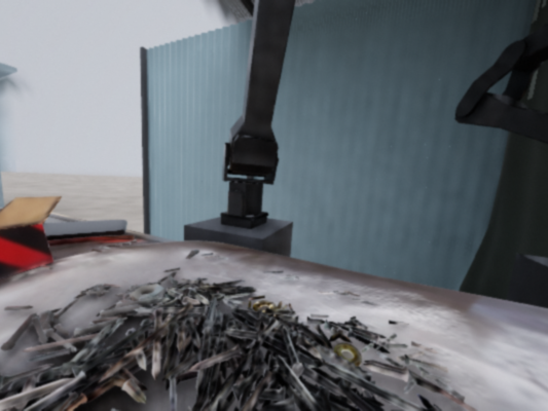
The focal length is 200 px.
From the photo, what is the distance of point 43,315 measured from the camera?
0.375ft

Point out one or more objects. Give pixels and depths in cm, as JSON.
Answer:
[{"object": "red-black box", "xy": [0, 249], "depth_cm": 15.2}, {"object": "black smartphone", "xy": [99, 226], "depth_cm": 27.7}]

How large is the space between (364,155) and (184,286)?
4.247ft

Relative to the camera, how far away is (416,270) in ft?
3.641

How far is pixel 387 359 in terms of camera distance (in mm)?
87

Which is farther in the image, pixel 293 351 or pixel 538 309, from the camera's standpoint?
pixel 538 309

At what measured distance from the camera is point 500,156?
0.882m

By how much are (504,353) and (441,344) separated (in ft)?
0.102

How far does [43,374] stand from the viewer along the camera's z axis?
79 mm

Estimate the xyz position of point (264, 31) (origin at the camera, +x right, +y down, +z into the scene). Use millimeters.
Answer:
(-7, -197, 224)

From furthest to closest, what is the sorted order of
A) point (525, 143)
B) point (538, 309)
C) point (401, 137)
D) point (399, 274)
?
point (399, 274) > point (401, 137) > point (525, 143) > point (538, 309)

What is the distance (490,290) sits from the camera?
78.8 centimetres

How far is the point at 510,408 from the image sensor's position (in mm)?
68

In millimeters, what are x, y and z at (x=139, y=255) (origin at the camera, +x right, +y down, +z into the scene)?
(-127, 48, 204)

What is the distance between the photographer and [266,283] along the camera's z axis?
0.158m

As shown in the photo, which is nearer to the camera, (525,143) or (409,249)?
(525,143)

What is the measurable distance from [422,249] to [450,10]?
4.214 feet

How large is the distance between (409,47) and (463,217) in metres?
0.997
